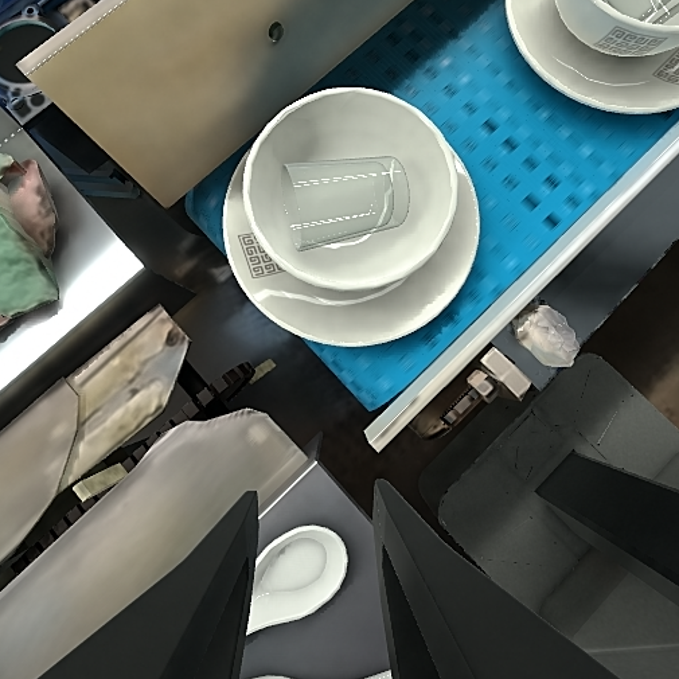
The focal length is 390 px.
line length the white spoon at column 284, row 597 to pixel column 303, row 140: 27 centimeters.
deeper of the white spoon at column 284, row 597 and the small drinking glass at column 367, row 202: The white spoon.
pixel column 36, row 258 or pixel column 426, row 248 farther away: Pixel column 36, row 258.
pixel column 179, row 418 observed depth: 30 centimeters.
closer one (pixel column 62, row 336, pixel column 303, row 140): Pixel column 303, row 140.
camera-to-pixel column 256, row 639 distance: 25 centimeters.
